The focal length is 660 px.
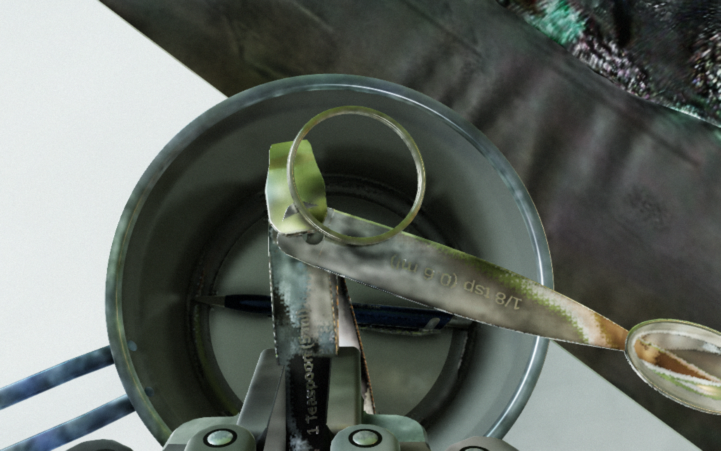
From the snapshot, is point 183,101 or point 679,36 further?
point 679,36

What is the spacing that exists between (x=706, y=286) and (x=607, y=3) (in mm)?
275

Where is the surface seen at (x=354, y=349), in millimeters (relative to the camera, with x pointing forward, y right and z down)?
(153, -1, 29)

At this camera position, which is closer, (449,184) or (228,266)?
(449,184)

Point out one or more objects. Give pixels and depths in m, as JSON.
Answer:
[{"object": "metal spoons", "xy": [656, 348], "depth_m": 0.159}, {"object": "pen", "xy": [411, 318], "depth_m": 0.341}]

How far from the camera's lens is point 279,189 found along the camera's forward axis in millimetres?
143

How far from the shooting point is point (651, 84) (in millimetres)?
623

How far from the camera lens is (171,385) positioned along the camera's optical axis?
0.912ft

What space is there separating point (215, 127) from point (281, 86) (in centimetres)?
3.2

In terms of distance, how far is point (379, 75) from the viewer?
2.059ft

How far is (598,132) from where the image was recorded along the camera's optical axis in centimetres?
62.2

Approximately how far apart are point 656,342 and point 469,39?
528 millimetres

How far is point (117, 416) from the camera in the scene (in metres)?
0.244

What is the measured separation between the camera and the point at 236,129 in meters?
0.284

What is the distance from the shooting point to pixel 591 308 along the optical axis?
1.895 ft

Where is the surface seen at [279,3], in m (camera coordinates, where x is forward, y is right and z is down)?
(0.643, -0.079, -0.217)

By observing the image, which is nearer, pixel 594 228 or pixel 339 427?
pixel 339 427

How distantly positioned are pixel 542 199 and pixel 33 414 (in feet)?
1.455
